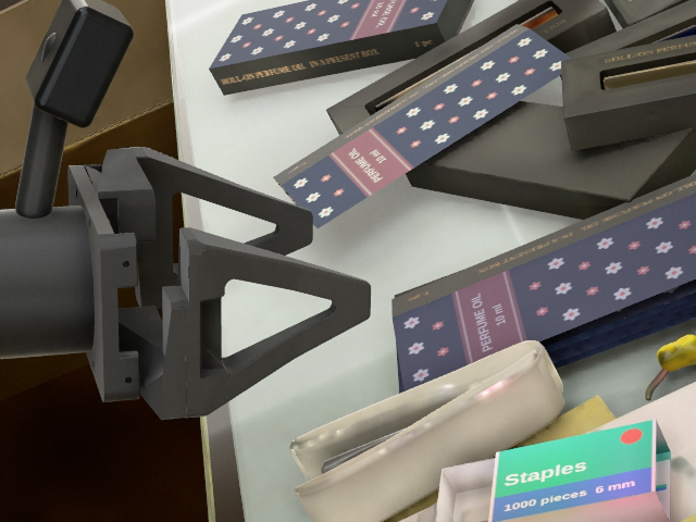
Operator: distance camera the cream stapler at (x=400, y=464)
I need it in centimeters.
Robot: 78.0
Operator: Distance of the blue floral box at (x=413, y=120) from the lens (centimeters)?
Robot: 99.9
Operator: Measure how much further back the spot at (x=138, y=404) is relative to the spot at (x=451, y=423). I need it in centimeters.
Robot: 70.3
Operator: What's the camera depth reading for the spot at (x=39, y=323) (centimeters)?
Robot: 68.2
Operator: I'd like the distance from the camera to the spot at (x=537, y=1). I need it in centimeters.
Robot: 105.2
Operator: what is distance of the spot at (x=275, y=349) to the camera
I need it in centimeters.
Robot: 67.7
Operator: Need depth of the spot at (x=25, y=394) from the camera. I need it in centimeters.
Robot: 146.9
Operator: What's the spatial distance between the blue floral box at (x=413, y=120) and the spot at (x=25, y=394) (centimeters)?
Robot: 58.4
